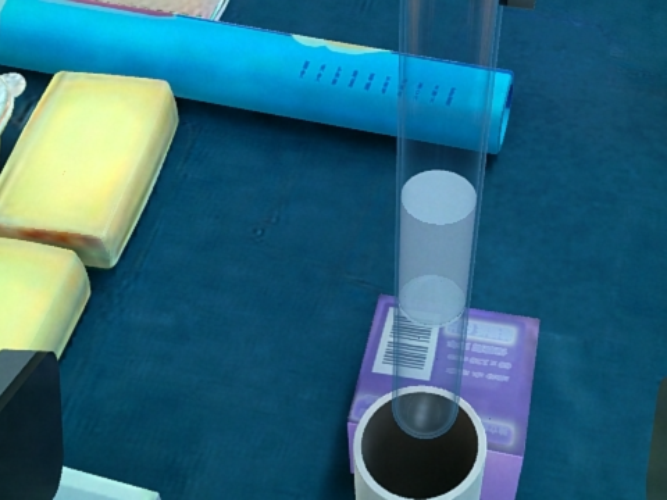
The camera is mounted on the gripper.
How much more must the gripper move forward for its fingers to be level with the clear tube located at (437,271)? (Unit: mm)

101 millimetres forward.

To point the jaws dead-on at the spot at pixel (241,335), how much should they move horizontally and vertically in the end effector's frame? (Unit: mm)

Go 63 millimetres left and 114 millimetres down.

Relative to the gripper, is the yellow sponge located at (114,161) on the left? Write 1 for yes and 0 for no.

1

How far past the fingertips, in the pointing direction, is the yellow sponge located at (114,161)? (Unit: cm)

I'd say 36.6 centimetres.

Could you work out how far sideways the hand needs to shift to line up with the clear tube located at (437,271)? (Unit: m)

Looks like 0.017 metres right.

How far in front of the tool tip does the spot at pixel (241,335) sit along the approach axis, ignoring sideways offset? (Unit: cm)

31.7 centimetres or so.

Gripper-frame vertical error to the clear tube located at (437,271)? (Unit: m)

Shift 0.012 metres down.

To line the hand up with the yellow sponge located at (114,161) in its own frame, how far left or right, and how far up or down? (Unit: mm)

Shift 130 millimetres left and 40 millimetres down.

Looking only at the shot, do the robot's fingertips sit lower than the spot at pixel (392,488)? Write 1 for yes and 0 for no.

0.

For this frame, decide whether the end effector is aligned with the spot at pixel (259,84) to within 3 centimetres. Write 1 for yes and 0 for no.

0

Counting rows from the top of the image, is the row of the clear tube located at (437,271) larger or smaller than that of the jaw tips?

The row number is smaller for the clear tube located at (437,271).

